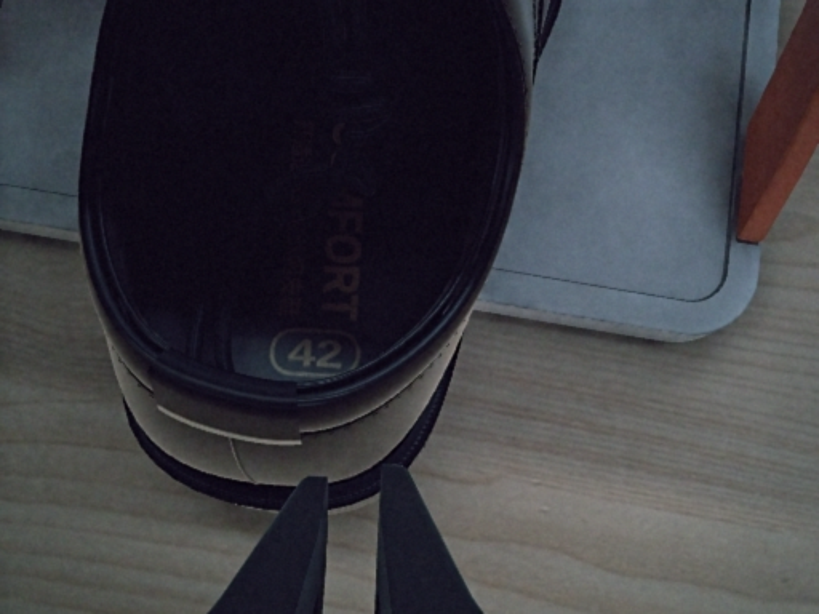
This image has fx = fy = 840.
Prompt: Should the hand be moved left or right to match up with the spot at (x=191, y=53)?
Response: left

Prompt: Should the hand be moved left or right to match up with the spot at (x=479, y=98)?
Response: right

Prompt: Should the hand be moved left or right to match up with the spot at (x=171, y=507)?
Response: left

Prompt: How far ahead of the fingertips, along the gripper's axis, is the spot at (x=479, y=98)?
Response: roughly 12.8 centimetres

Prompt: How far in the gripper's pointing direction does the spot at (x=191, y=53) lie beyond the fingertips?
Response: roughly 11.8 centimetres

